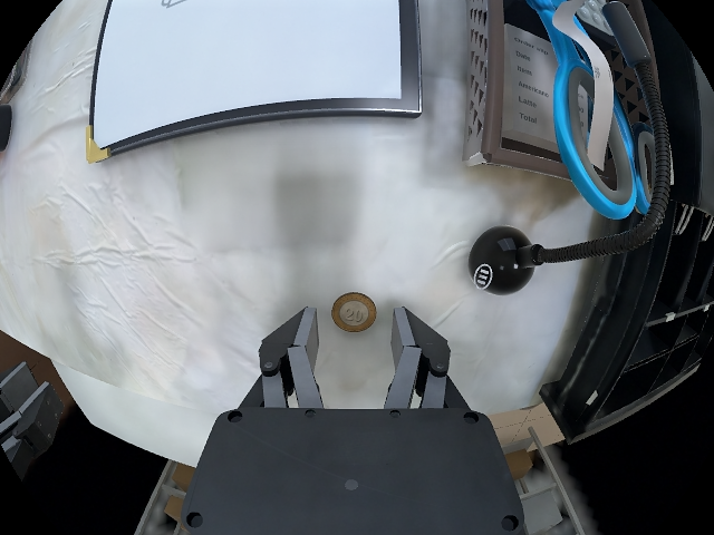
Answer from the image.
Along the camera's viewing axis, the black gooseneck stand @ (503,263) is 14 cm out.
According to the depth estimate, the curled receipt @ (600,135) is 7 cm from the camera.
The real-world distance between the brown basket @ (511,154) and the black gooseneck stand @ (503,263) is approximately 8 cm.
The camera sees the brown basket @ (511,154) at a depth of 8 cm.
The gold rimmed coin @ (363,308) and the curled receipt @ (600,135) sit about 16 cm from each other.
